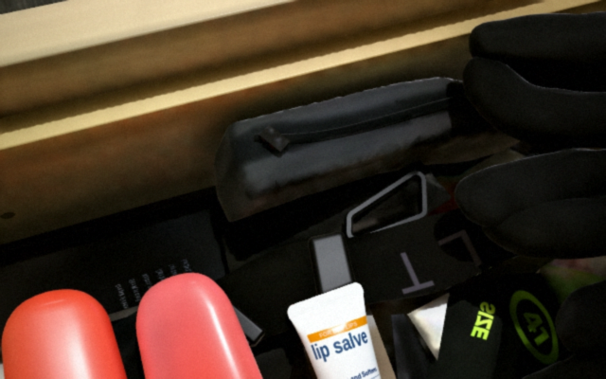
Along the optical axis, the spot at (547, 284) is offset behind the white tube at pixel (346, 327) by 2.0 inches.
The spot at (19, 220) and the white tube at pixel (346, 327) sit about 5.5 inches from each other.
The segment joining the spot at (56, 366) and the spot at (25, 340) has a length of 0.5 inches.
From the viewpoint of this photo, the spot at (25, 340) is 8.6 inches away.
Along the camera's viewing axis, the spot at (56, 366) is 8.6 inches out.
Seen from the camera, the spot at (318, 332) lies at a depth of 9.3 inches.
